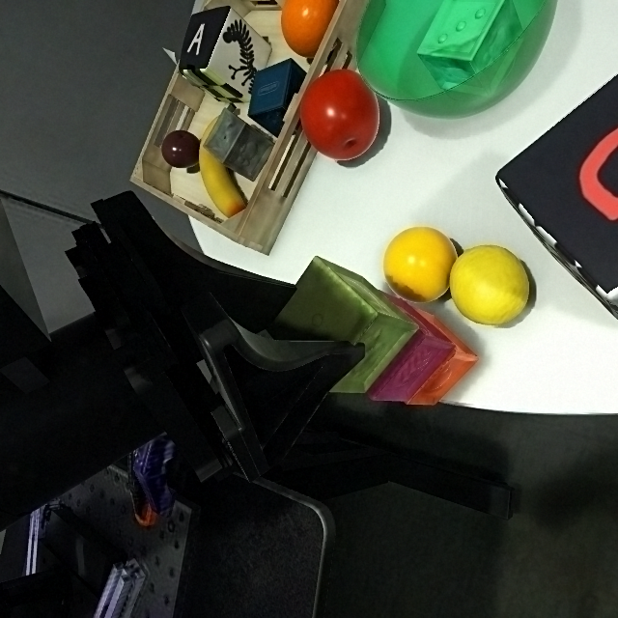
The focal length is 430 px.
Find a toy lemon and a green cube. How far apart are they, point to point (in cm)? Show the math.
Toy lemon: at (495, 294), depth: about 29.2 cm
Green cube: at (345, 299), depth: about 22.6 cm
Difference in the image plane: about 10.8 cm
Depth difference = 29.2 - 22.6 = 6.6 cm
Distance = sqrt(difference in the image plane^2 + depth difference^2) = sqrt(10.8^2 + 6.6^2) = 12.7 cm
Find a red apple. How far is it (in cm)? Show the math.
Position in the image: (338, 126)
Opposite edges: (314, 81), (366, 150)
Apparent size = sqrt((366 - 314)^2 + (150 - 81)^2) = 86 px
True size: about 7.9 cm
Distance = focal length * true size / apparent size = 430 * 7.9 / 86 = 39.5 cm
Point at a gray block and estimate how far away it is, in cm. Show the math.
Position in the image: (236, 151)
Opposite edges: (225, 166), (251, 125)
Apparent size = sqrt((251 - 225)^2 + (166 - 125)^2) = 49 px
True size: about 5.4 cm
Distance = focal length * true size / apparent size = 430 * 5.4 / 49 = 47.4 cm
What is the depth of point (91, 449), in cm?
15.1
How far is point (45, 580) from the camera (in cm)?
46.2
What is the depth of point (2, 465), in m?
0.138
